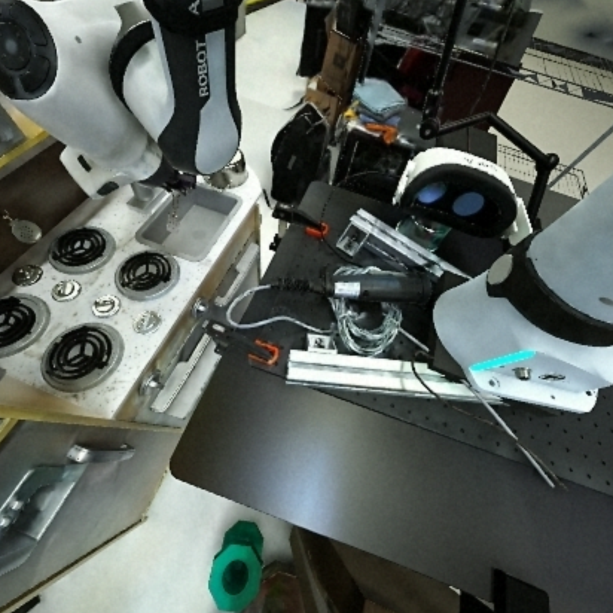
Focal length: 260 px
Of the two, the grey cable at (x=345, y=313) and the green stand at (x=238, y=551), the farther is the green stand.
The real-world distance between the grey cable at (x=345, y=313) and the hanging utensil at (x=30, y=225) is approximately 65.0 cm.
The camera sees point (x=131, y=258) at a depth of 56.5 cm.
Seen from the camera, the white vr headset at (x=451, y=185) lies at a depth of 45.4 cm.
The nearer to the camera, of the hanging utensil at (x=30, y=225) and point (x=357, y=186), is the hanging utensil at (x=30, y=225).
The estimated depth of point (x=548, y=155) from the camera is 49.2 cm.
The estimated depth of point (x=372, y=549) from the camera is 29.4 cm.
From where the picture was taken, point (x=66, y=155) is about 34.2 cm away.
